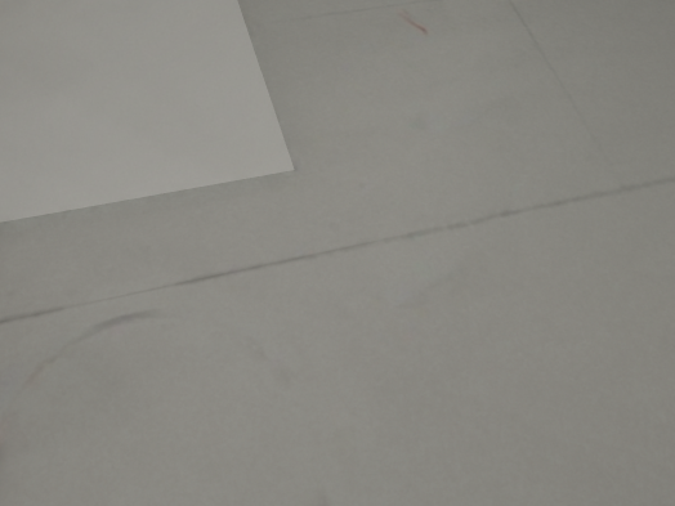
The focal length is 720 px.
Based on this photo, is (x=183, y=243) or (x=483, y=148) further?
(x=483, y=148)

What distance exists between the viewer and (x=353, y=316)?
7.72 inches

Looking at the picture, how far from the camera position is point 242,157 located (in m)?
0.21

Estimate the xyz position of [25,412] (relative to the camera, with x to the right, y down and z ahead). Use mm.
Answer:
(-76, 39, 170)

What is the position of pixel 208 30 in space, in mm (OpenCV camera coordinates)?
(-44, -75, 239)

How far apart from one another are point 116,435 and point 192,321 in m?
0.04

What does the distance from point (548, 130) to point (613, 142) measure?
2.2cm

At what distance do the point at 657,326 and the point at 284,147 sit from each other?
119 millimetres

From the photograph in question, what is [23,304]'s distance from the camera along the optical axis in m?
0.18

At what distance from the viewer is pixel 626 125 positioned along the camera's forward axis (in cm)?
24.5

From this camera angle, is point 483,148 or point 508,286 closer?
point 508,286

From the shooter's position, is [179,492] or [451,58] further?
[451,58]

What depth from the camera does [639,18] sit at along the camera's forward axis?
0.27 m

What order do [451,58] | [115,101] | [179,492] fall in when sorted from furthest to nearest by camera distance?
[451,58] → [115,101] → [179,492]

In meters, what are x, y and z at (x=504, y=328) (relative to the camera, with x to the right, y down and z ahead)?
(0.045, 0.021, 0.201)

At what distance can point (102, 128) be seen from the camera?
0.700 feet

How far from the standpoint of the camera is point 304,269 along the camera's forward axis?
0.20 meters

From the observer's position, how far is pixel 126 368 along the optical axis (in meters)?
0.18

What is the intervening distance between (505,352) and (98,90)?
0.14m

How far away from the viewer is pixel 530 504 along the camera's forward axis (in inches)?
7.01

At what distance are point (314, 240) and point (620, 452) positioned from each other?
97 millimetres

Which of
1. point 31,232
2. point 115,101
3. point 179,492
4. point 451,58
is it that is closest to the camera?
point 179,492
